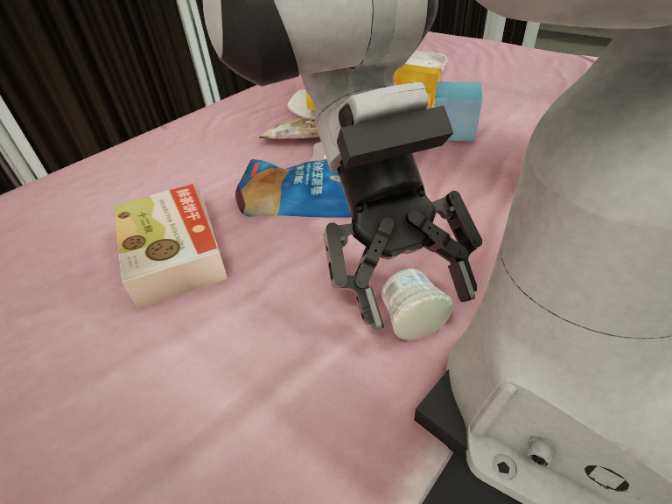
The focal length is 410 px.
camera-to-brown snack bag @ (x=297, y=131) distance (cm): 69
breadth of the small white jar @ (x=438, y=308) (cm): 6
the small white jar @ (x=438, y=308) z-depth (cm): 38
